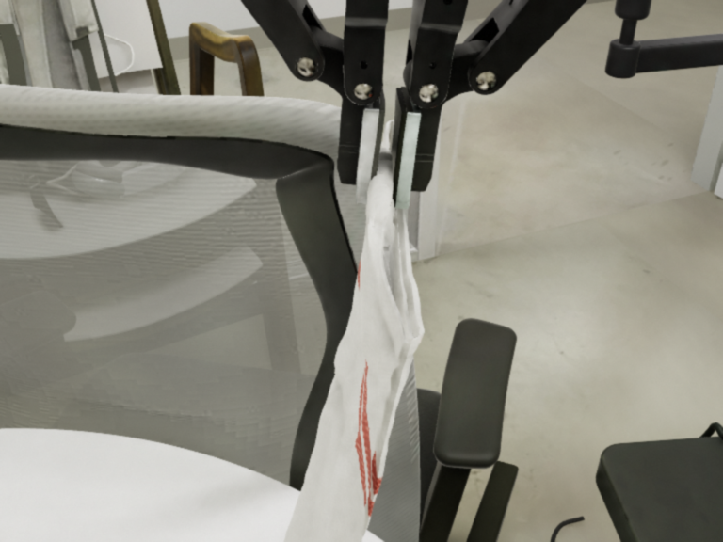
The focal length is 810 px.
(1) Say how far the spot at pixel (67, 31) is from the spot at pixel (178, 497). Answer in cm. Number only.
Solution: 101.6
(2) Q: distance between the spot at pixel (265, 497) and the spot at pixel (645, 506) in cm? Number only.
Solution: 27.3
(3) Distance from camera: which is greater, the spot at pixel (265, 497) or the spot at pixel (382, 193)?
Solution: spot at pixel (265, 497)
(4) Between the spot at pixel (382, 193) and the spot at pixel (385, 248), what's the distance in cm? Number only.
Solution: 1.9
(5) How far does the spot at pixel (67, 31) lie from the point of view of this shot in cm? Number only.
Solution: 136.7
